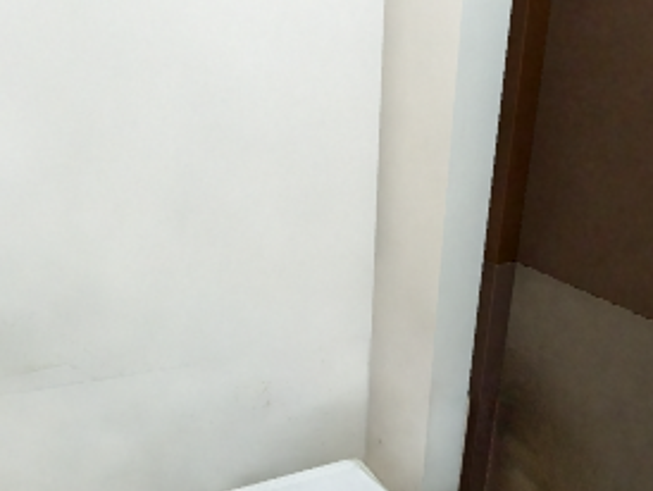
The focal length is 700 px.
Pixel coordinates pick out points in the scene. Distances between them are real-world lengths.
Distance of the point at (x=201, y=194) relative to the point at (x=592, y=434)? 104 centimetres
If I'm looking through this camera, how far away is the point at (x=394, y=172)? 179 centimetres
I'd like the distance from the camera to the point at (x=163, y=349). 171 centimetres
